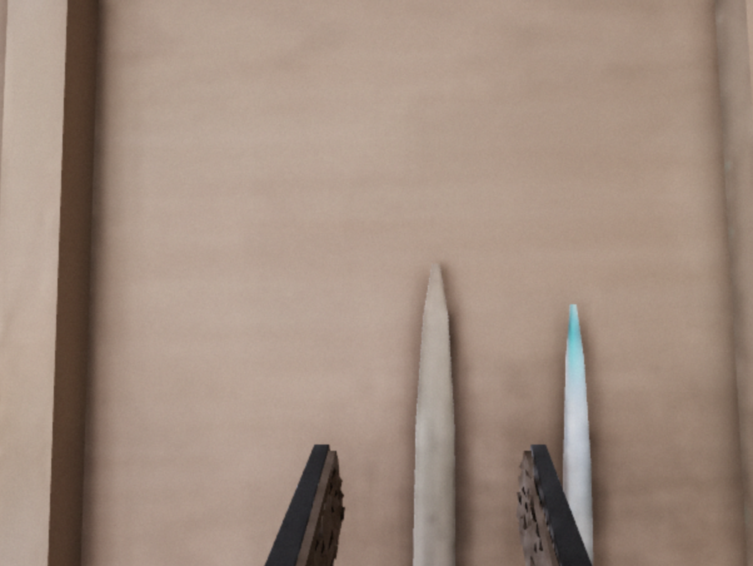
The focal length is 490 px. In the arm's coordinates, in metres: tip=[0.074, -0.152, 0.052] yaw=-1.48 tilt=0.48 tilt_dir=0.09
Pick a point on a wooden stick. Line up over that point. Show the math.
Wooden stick: at (433, 511)
Where the gripper would land: (431, 450)
Gap right in the image ≈ 0.001 m
Gap up in the image ≈ -0.021 m
Image right, in the arm's axes = (cos(yaw), sin(yaw)) = (cos(-1.48), sin(-1.48)) = (0.091, -0.996)
Image up, in the arm's axes = (-sin(yaw), cos(yaw)) = (0.996, 0.091)
Move = gap right × image right + gap up × image up = 0.001 × (0.091, -0.996) + (-0.021) × (0.996, 0.091) = (-0.021, -0.003) m
Target = tip + move = (0.074, -0.152) + (-0.021, -0.003) = (0.053, -0.155) m
Distance to move = √((-0.021)² + (-0.003)²) = 0.021 m
Lined up to begin with (within 0.02 m)? 0.021 ≥ 0.02, so no
